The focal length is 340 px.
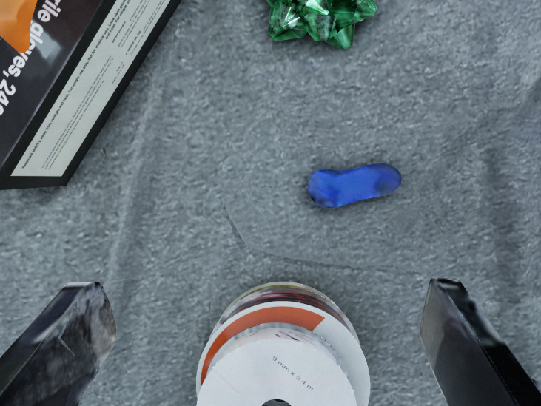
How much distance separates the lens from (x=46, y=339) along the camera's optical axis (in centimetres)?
7.1

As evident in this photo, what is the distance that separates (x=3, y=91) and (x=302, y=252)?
0.609 ft

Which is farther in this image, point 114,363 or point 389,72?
point 114,363

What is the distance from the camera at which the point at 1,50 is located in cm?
17.3

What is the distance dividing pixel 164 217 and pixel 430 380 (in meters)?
0.218

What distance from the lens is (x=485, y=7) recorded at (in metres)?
0.210

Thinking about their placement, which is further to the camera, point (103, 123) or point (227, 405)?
point (103, 123)

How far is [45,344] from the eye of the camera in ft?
0.231

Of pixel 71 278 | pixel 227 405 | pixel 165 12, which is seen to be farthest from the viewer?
pixel 71 278

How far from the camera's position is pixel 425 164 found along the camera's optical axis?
217mm

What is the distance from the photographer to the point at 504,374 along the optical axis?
59 millimetres

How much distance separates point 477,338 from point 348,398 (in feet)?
0.410

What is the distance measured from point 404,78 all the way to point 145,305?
0.766ft

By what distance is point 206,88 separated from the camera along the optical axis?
227 millimetres

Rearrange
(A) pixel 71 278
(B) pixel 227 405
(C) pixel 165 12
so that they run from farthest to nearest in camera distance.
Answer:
(A) pixel 71 278, (C) pixel 165 12, (B) pixel 227 405

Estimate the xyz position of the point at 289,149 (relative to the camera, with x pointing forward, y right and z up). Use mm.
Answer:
(230, 13, 36)

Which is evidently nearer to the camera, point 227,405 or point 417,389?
point 227,405

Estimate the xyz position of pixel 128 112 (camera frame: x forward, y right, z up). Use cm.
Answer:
(22.9, -9.3, 6.0)

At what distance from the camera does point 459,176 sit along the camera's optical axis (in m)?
0.220

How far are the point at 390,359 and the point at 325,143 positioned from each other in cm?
15.8

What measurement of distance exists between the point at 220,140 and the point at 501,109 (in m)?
0.182

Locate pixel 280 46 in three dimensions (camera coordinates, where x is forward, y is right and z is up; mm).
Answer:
(220, 7, 101)

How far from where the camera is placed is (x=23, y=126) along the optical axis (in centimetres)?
17.6
